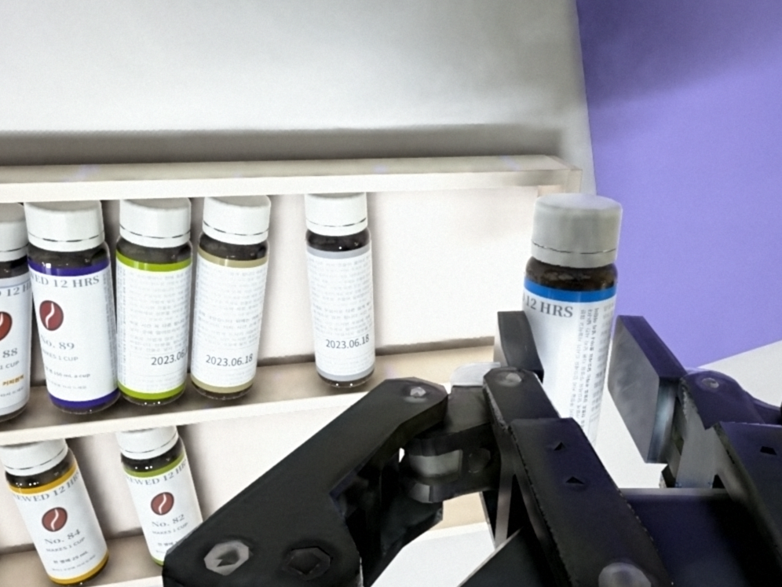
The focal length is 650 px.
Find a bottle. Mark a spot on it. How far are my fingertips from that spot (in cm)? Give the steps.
Where the fingertips would meet: pixel (563, 347), depth ≈ 17.0 cm
Bottle: pixel (347, 336), depth ≈ 24.4 cm
Ahead = object depth - fingertip depth = 24.4 - 17.0 = 7.4 cm
Right of the fingertips ≈ -7.0 cm
Down from the fingertips ≈ -0.3 cm
Total distance = √(ahead² + right² + down²) = √(7.4² + (-7.0)² + (-0.3)²) = 10.2 cm
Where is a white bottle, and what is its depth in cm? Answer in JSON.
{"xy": [82, 303], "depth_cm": 21.5}
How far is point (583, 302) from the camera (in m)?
0.15
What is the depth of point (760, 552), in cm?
8.2
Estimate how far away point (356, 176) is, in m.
0.21
